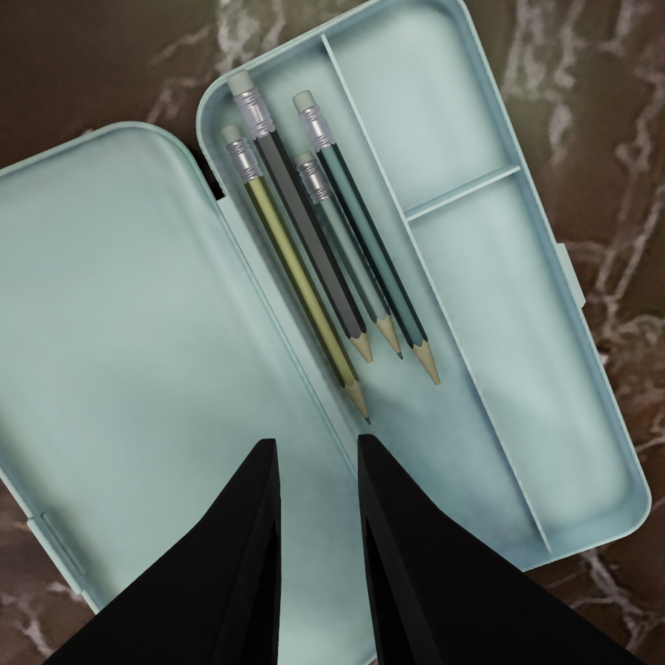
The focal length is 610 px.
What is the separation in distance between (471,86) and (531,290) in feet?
0.233

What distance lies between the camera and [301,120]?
195 mm

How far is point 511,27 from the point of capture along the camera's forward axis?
190 millimetres

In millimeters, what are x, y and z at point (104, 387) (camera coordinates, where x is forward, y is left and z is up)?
(187, 70, -17)

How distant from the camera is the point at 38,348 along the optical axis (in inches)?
7.07

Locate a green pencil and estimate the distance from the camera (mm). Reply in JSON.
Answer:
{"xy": [360, 219], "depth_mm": 201}

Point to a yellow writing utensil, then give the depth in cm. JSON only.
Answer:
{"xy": [302, 283], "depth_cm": 20.9}

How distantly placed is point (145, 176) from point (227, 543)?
14.1cm

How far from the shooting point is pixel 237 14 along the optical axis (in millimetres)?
192

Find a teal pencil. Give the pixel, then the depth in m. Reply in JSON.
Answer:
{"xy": [333, 219], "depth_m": 0.201}

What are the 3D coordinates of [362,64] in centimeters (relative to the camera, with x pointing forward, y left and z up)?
(19.3, -1.0, 8.5)

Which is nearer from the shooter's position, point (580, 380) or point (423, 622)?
point (423, 622)

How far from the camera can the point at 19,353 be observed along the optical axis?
178 mm

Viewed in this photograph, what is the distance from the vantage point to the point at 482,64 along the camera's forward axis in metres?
0.175

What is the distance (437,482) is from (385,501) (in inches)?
6.39

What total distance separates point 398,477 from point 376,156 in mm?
122

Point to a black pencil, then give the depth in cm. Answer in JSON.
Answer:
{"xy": [348, 319], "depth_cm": 21.0}

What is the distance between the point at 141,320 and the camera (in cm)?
18.9

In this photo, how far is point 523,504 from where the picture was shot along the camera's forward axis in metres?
0.239

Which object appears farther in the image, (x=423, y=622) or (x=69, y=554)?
(x=69, y=554)
